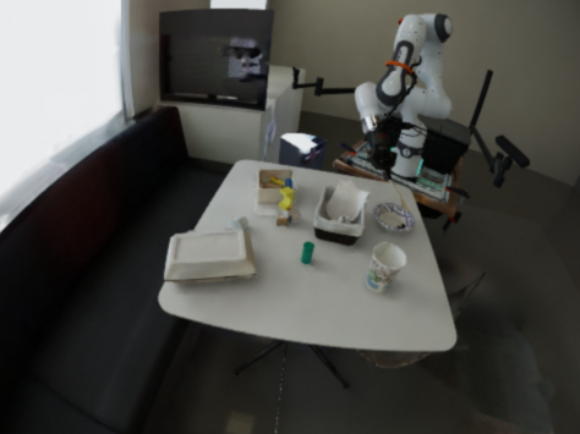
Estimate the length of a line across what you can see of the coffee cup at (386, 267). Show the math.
Physical size ≈ 13.0 cm
Edge pixels: (381, 292), (392, 243)
Size in the image = sqrt((392 - 381)^2 + (292 - 243)^2) = 50 px
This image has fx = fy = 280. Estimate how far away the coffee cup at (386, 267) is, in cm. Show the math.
Depth = focal length * physical size / size in the image = 280 * 13.0 / 50 = 72.8 cm
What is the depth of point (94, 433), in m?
0.42
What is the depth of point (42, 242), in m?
0.62
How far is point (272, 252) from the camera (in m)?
0.76
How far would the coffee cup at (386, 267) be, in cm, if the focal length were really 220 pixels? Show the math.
Depth = focal length * physical size / size in the image = 220 * 13.0 / 50 = 57.2 cm
